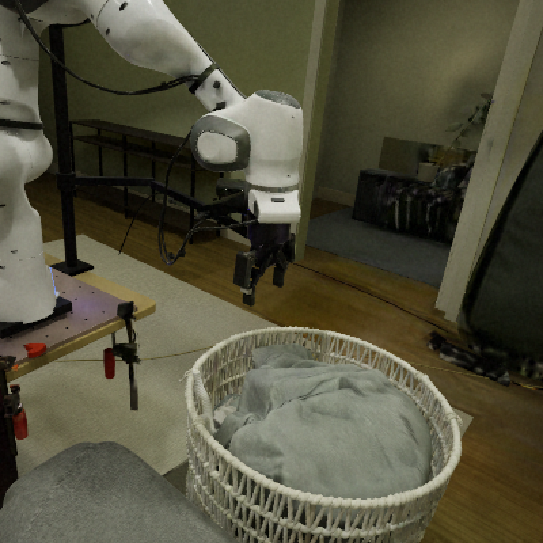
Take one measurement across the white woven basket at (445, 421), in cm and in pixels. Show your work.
Real size: about 51.0 cm
Opposite edges: (185, 435), (459, 435)
Apparent size = 459 - 185 = 274 px
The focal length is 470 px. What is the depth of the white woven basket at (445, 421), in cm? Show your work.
Distance = focal length * real size / apparent size = 470 * 51.0 / 274 = 87.5 cm
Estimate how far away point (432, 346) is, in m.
2.550
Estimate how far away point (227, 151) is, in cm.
71.3
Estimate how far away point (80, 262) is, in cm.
138.5
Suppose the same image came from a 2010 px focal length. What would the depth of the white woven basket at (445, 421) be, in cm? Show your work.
Distance = focal length * real size / apparent size = 2010 * 51.0 / 274 = 374.1 cm
